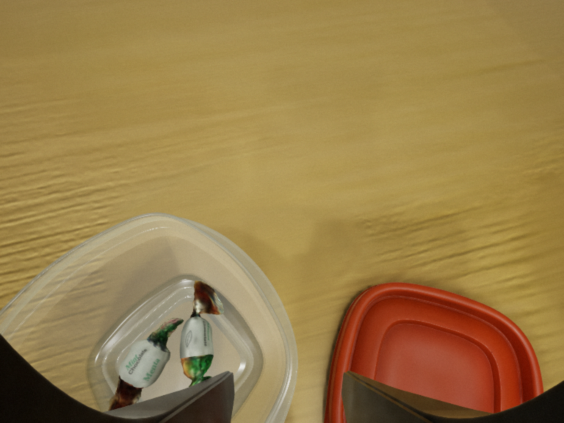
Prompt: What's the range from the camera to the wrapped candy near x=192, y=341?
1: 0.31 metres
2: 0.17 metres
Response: 2

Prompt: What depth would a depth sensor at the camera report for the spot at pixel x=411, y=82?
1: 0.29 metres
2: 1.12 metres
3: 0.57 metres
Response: 1

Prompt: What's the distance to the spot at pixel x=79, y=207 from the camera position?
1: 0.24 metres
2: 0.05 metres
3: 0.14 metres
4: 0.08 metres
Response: 1

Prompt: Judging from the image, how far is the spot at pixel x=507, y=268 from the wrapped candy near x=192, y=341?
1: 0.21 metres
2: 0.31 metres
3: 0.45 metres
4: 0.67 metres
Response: 1

